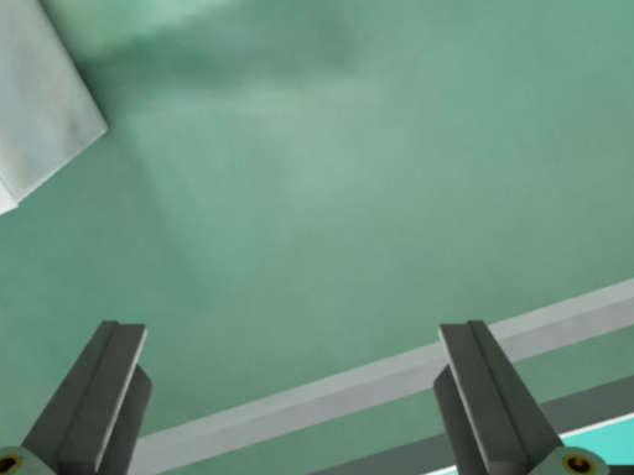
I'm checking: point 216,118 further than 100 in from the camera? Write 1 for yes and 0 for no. 0
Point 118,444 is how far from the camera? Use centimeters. approximately 16.6 cm
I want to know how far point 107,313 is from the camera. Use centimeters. approximately 114.9 cm
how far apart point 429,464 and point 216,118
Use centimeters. approximately 75.3 cm
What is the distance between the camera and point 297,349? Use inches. approximately 46.7 in
